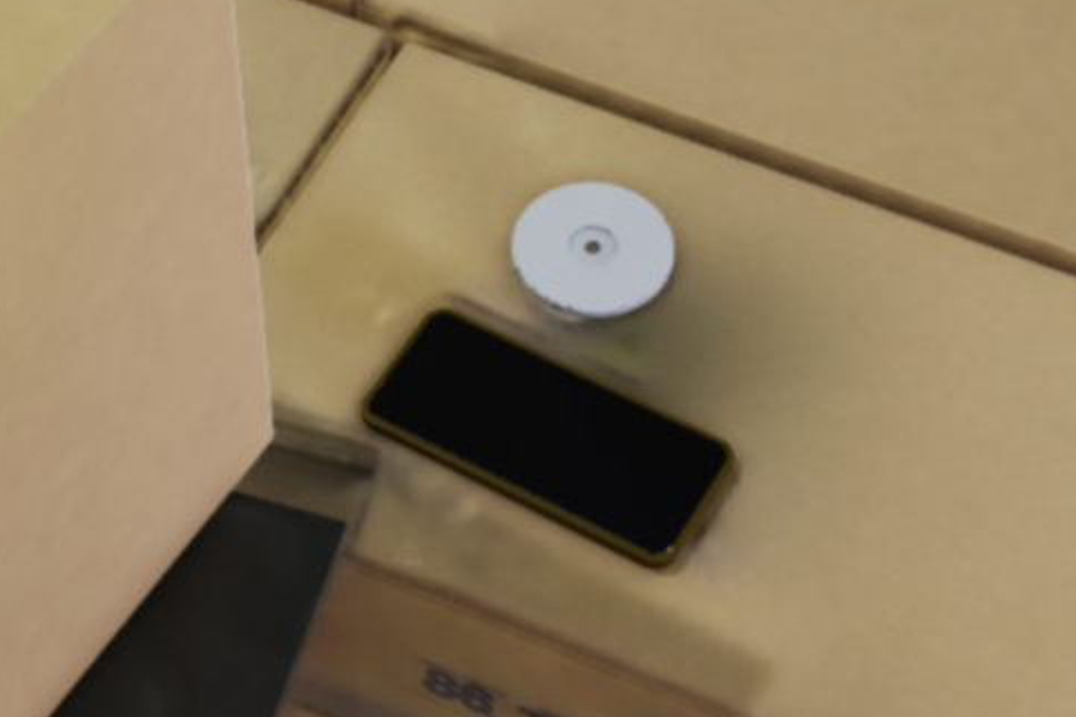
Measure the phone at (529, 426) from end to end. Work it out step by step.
True size: about 16.7 cm
Edge pixels: (393, 358), (705, 514)
Size in pixels = sqrt((705 - 393)^2 + (514 - 358)^2) = 349 px
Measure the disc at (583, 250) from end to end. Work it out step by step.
True size: about 8.0 cm
Edge pixels: (511, 250), (674, 250)
Size in pixels = 674 - 511 = 163 px
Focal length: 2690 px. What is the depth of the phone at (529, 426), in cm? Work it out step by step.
Depth = focal length * true size / size in pixels = 2690 * 16.7 / 349 = 128.7 cm
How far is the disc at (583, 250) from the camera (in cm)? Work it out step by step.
Depth = focal length * true size / size in pixels = 2690 * 8.0 / 163 = 132.0 cm
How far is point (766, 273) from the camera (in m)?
1.321
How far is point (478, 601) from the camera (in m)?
1.211
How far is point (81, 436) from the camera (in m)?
1.008
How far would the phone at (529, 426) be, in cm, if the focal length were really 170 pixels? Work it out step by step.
Depth = focal length * true size / size in pixels = 170 * 16.7 / 349 = 8.1 cm
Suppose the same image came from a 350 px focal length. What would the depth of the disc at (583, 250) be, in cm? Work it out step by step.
Depth = focal length * true size / size in pixels = 350 * 8.0 / 163 = 17.2 cm
